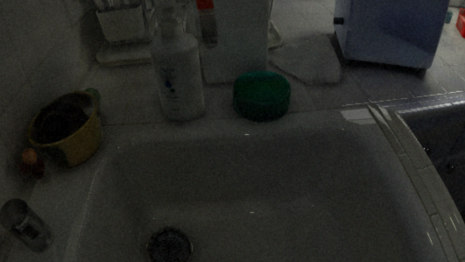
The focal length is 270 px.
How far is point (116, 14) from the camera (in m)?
0.576
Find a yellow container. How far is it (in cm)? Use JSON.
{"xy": [66, 136], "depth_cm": 37.2}
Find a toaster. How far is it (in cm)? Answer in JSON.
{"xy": [412, 9], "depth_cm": 41.3}
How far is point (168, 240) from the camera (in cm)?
45.5
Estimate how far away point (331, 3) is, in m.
0.860
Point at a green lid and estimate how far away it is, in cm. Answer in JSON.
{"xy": [266, 92], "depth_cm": 42.5}
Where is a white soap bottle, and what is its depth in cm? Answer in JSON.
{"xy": [170, 63], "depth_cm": 37.6}
